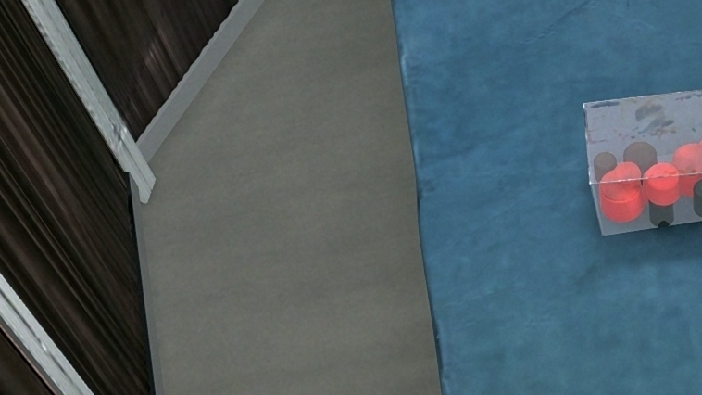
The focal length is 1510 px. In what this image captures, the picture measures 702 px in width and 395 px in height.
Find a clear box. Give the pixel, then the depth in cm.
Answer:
(687, 141), 115.5 cm

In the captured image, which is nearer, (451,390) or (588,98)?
(451,390)

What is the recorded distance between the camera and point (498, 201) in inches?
49.49

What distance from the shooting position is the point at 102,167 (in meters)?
2.09

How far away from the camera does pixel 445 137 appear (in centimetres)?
130.6

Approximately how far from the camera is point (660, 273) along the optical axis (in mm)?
1186

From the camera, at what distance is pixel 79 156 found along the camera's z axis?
1.98 metres

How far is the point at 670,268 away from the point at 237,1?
1299mm

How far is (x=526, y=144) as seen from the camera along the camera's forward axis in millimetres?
1284

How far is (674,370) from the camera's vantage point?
1137 millimetres

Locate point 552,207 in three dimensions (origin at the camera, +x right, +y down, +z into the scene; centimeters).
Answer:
(16.6, 0.8, 124.2)

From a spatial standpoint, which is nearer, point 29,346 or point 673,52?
point 673,52

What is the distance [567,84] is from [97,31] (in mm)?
950

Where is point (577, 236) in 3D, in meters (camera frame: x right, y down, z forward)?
(0.184, 0.032, 1.221)

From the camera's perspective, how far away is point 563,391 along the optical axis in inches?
45.16

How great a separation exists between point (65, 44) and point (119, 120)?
197mm

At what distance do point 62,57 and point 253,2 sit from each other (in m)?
0.46
